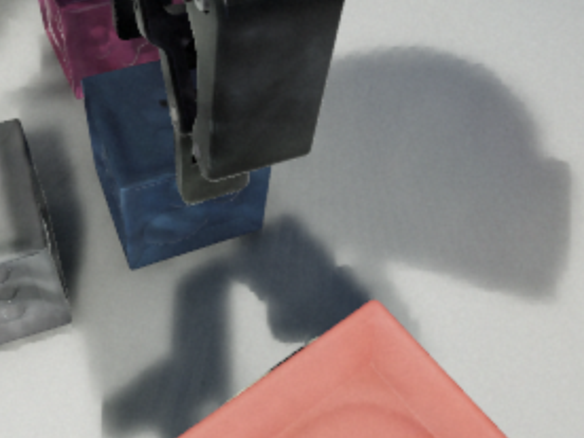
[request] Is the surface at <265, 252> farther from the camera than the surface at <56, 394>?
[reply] Yes
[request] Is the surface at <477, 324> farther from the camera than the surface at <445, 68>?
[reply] No
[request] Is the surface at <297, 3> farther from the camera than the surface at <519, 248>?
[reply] No
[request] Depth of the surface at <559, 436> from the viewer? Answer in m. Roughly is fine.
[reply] Approximately 0.25 metres.
